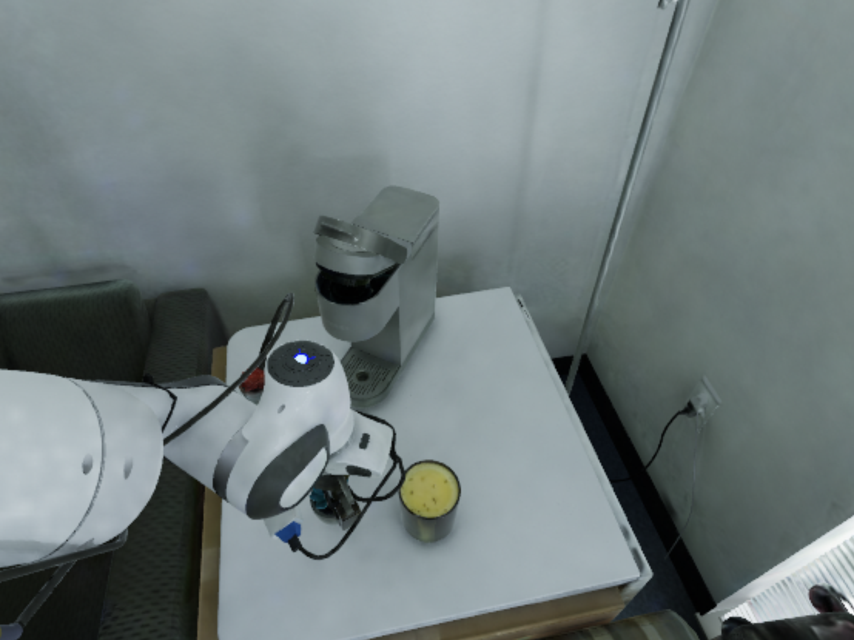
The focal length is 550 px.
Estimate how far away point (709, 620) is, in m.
1.335
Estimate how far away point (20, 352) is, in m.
1.077
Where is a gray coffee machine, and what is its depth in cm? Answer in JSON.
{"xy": [363, 273], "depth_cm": 75.5}
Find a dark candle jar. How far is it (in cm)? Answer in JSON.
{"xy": [433, 489], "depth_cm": 78.7}
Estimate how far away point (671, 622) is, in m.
0.791
